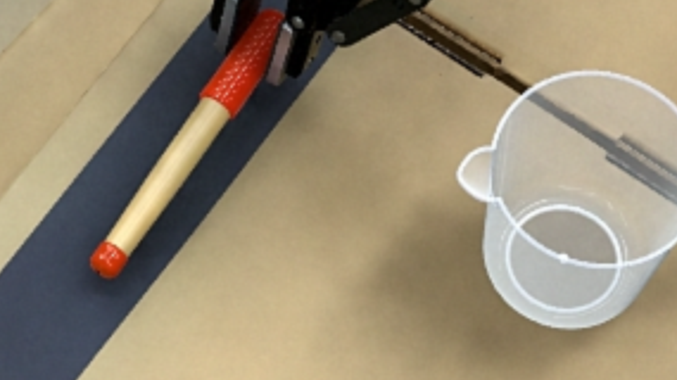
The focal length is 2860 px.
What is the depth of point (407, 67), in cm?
119.1
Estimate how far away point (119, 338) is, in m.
1.141
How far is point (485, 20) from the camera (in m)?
1.203
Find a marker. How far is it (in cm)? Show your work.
Pixel: (195, 129)
Edge pixels: (99, 272), (219, 102)
Span in the image = sqrt((219 - 99)^2 + (272 - 102)^2) = 208 px
Real span: about 8.6 cm
Distance from the camera = focal length * real span / span in the image = 2860 * 8.6 / 208 = 118.2 cm
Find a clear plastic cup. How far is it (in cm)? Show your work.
Pixel: (576, 245)
Edge pixels: (569, 74), (660, 265)
Span in the image = sqrt((660 - 569)^2 + (265 - 74)^2) = 212 px
Real span: about 8.3 cm
Distance from the camera = focal length * real span / span in the image = 2860 * 8.3 / 212 = 112.0 cm
